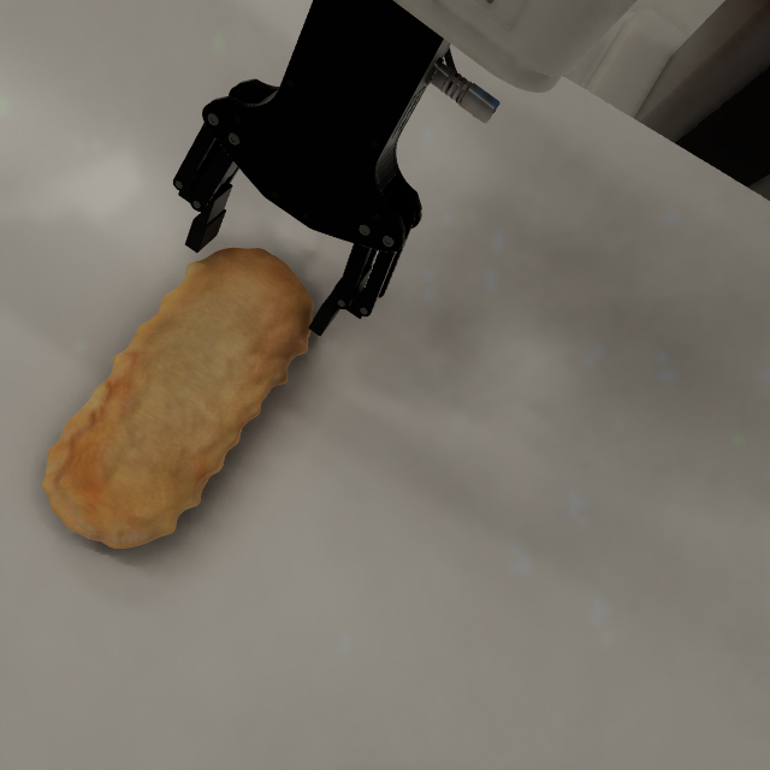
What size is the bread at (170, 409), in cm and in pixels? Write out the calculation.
Physical span ≈ 15.0 cm
Endpoints: (81, 535), (279, 258)
Span in the image = √((279 − 81)² + (535 − 258)²) = 340 px
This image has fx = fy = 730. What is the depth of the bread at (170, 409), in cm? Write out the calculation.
Distance = focal length × physical span / span in the image = 730 × 15.0 / 340 = 32.2 cm
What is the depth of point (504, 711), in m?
0.361
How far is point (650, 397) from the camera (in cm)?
39.3
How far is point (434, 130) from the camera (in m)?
0.392
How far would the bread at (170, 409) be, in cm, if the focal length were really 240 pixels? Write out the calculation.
Distance = focal length × physical span / span in the image = 240 × 15.0 / 340 = 10.6 cm
